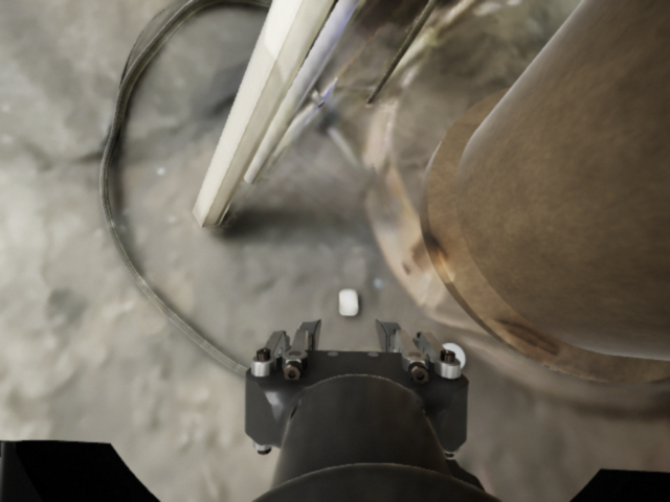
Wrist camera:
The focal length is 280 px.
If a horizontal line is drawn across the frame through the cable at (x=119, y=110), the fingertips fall below it.
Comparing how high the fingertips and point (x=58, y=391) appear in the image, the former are higher.
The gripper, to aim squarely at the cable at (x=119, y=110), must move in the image up.
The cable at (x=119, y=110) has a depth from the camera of 29 centimetres.
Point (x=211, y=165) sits 18 centimetres from the gripper's fingertips.
